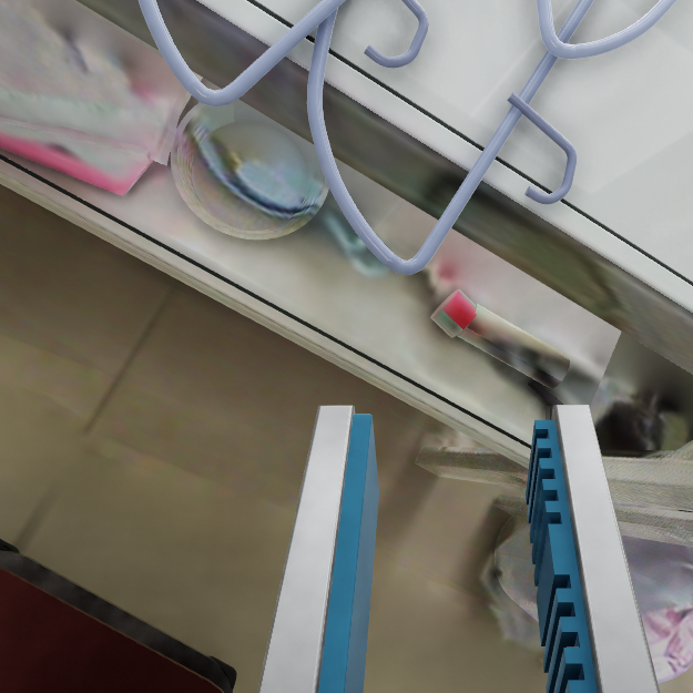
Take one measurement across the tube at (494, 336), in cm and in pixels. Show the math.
True span ≈ 13.6 cm
Opposite edges: (441, 304), (563, 379)
Span in pixels = √((563 − 441)² + (379 − 304)²) = 143 px
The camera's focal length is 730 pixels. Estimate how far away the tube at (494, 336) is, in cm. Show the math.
Distance = focal length × true span / span in pixels = 730 × 13.6 / 143 = 69.4 cm
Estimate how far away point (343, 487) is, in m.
0.107
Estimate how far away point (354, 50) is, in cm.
24.3
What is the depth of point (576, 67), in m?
0.270
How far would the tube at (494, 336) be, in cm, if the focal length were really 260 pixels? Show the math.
Distance = focal length × true span / span in pixels = 260 × 13.6 / 143 = 24.7 cm
